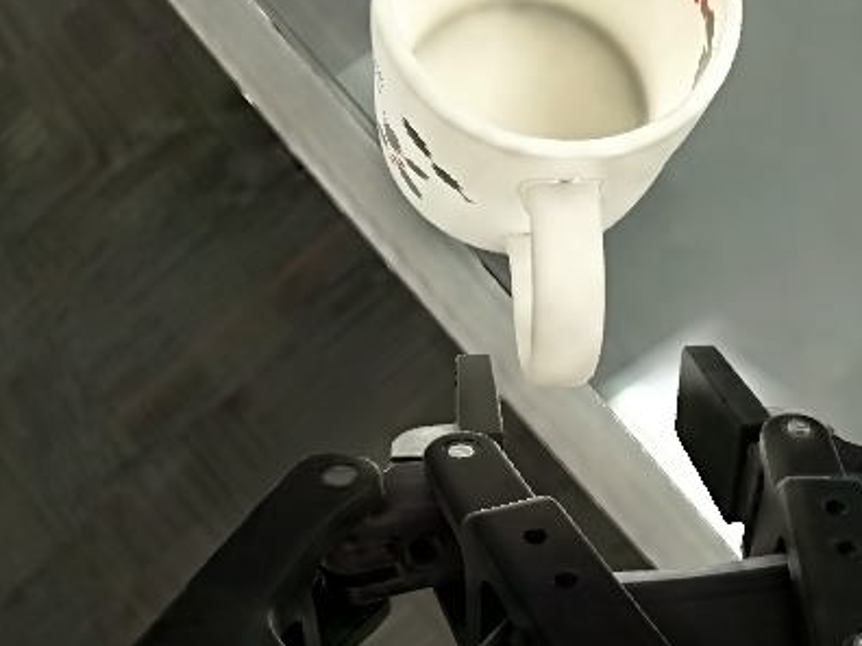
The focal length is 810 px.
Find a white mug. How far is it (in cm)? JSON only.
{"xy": [536, 5], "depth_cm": 27.8}
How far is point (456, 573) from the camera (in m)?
0.121
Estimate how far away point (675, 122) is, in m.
0.172
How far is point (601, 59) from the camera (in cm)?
27.8
